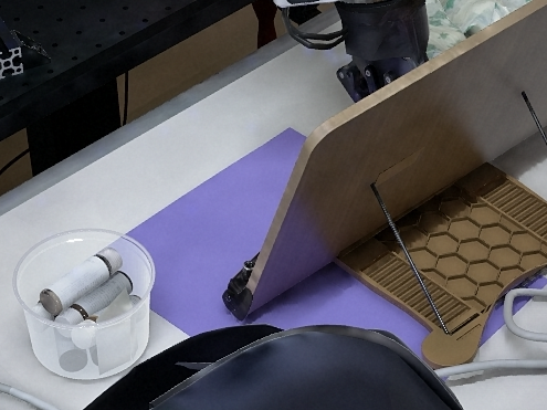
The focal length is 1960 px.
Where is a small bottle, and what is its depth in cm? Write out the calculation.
Location: (88, 273)
Edges: (43, 307), (107, 262)
Span in pixels = sqrt((107 - 43)**2 + (307 - 262)**2) = 78 px
Physical span ~ 6.5 cm
Depth = focal length * physical span / span in pixels = 1960 * 6.5 / 78 = 163.3 cm
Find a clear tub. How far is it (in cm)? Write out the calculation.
Location: (118, 343)
Edges: (68, 231), (115, 373)
Span in pixels = sqrt((115 - 68)**2 + (373 - 231)**2) = 150 px
Physical span ~ 12.9 cm
Depth = focal length * physical span / span in pixels = 1960 * 12.9 / 150 = 168.6 cm
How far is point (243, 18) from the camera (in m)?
3.22
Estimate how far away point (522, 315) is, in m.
1.68
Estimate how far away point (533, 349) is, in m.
1.65
